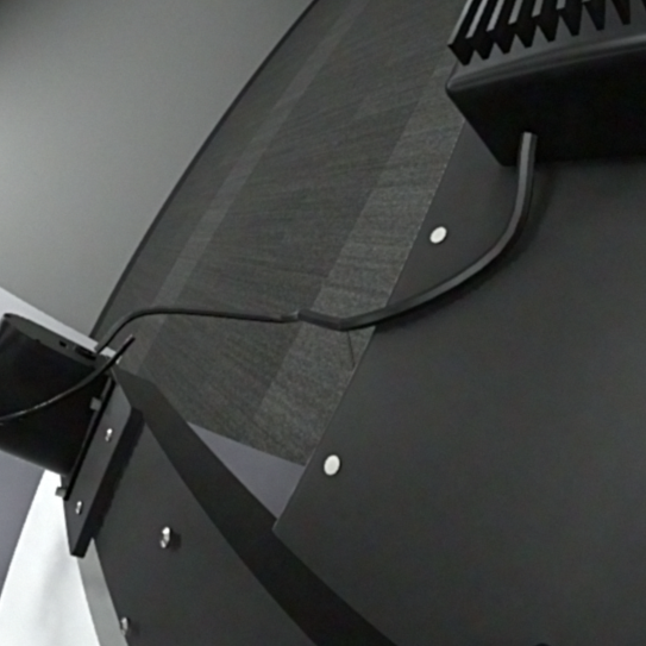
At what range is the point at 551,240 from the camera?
125 millimetres

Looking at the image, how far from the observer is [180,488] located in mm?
164

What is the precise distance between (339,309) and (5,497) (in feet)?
3.764

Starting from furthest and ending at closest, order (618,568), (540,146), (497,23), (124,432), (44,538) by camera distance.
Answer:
(44,538) > (124,432) > (540,146) > (497,23) > (618,568)

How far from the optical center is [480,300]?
13.7 cm

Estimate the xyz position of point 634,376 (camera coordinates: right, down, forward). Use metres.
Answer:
(0.077, 0.015, 0.089)

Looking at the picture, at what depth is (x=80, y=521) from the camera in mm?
208

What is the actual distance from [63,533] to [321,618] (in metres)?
0.368

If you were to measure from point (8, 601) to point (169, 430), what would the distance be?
520 mm

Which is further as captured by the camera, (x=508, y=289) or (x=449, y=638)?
(x=508, y=289)

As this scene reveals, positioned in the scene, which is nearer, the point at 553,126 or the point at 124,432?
the point at 553,126

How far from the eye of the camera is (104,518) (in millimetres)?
210

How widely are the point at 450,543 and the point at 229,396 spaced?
5.538 ft

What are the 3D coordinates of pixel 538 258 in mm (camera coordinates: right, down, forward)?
(68, -19, 126)

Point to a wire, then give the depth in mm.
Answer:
(488, 258), 133 mm

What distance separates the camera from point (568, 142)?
0.388 feet

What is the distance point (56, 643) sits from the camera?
257 millimetres

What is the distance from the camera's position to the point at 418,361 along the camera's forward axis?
0.477ft
